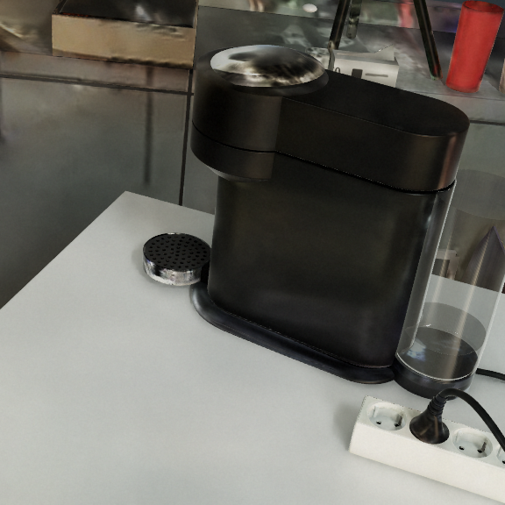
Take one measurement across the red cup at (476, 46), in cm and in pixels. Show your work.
Physical span ≈ 7.0 cm
Endpoints: (454, 42), (491, 50)
Span in pixels = √((491 - 454)² + (50 - 42)²) = 38 px
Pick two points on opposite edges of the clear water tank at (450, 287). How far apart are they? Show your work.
Physical span ≈ 8.8 cm
Endpoints: (414, 278), (498, 300)
Span in pixels = √((498 - 414)² + (300 - 278)²) = 87 px
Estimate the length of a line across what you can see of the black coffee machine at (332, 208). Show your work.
Physical span ≈ 33.4 cm
Endpoints: (331, 70), (334, 375)
Span in pixels = √((334 - 331)² + (375 - 70)²) = 305 px
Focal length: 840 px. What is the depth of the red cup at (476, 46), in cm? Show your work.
Depth = focal length × physical span / span in pixels = 840 × 7.0 / 38 = 154.7 cm
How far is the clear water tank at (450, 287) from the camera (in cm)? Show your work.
Depth = focal length × physical span / span in pixels = 840 × 8.8 / 87 = 85.0 cm
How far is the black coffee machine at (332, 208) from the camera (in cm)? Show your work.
Depth = focal length × physical span / span in pixels = 840 × 33.4 / 305 = 92.0 cm
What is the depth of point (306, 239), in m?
0.888
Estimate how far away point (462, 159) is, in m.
1.634
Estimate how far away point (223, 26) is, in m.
1.758
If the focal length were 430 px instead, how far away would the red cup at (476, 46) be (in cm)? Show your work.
Depth = focal length × physical span / span in pixels = 430 × 7.0 / 38 = 79.2 cm
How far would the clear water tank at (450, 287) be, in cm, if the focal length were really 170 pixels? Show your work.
Depth = focal length × physical span / span in pixels = 170 × 8.8 / 87 = 17.2 cm
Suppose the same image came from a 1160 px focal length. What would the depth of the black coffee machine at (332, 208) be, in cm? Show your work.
Depth = focal length × physical span / span in pixels = 1160 × 33.4 / 305 = 127.0 cm
